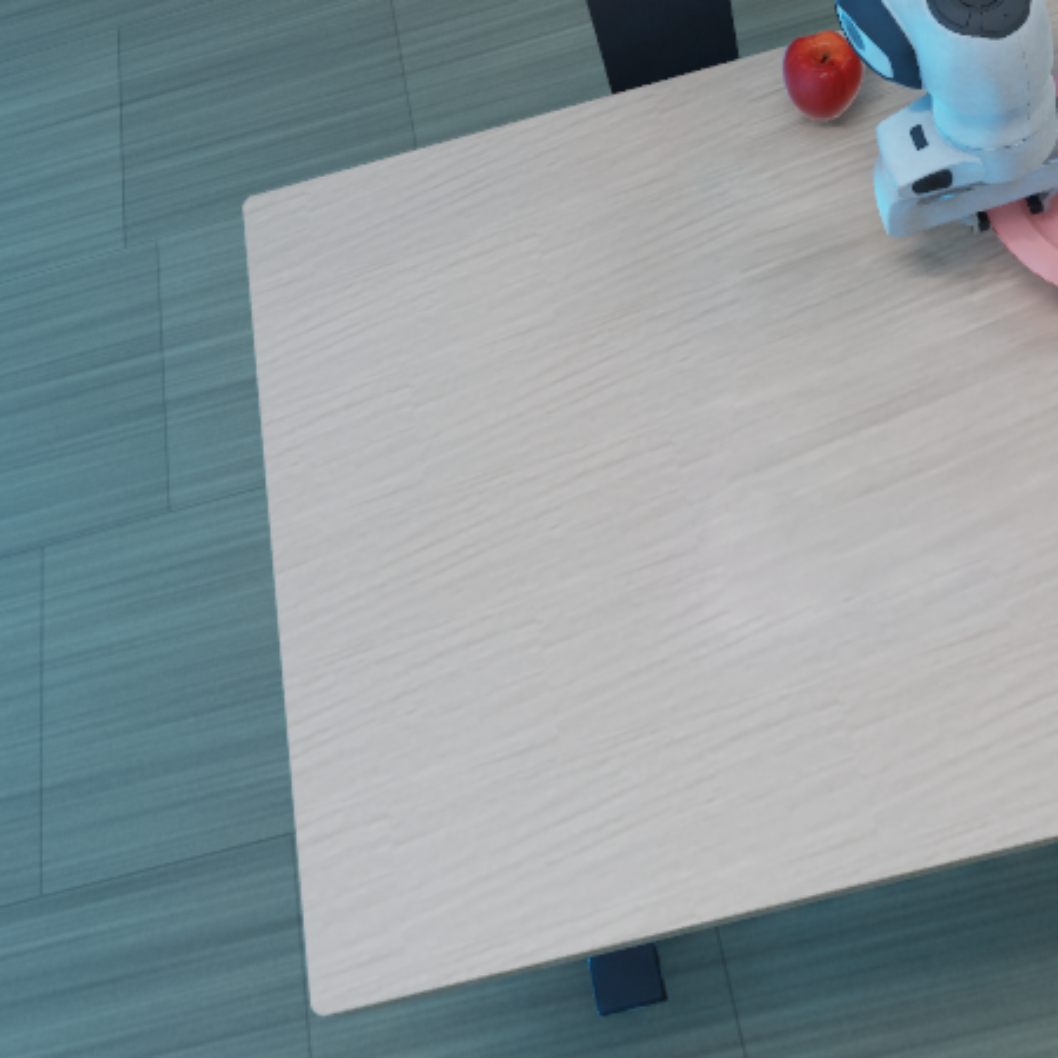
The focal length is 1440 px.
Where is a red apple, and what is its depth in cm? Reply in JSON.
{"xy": [817, 83], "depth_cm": 129.8}
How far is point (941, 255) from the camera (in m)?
1.267
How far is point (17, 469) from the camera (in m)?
2.167
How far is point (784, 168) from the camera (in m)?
1.343
